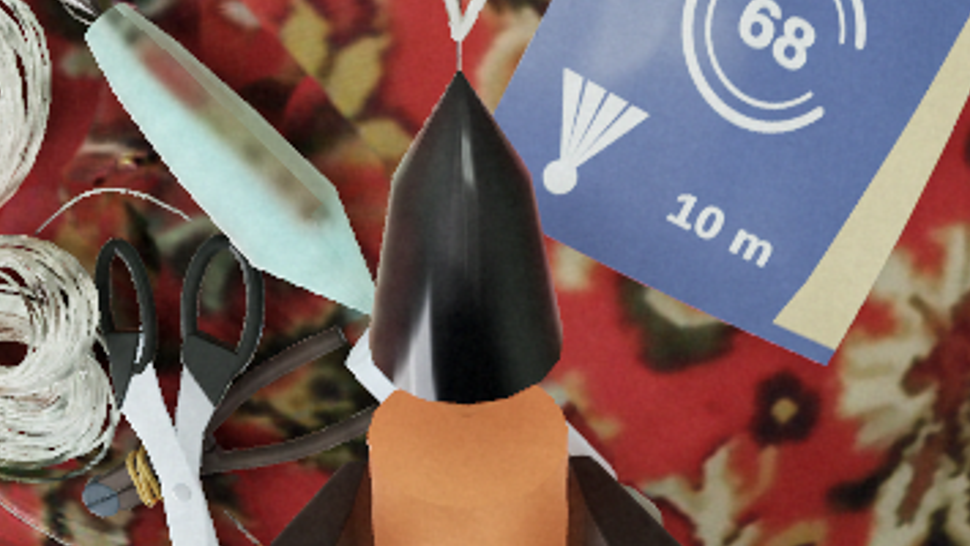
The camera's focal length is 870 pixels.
(1) Give me the side offset to the dark brown handled pliers at (277,367), measured from the fingertips. Write numbers in words.
Solution: Fifty-one millimetres left.
(2) Give me the side offset to the black handled scissors at (181,462), measured from the fingertips. Write numbers in words.
Solution: Eighty millimetres left.
(3) Give me the side offset to the blue string packet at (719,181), measured from the fingertips. Write numbers in words.
Solution: Seventy-two millimetres right.
(4) how far ahead of the gripper tips is the dark brown handled pliers at (277,367) along its axis
Write numbers in words.
Solution: One hundred eleven millimetres.
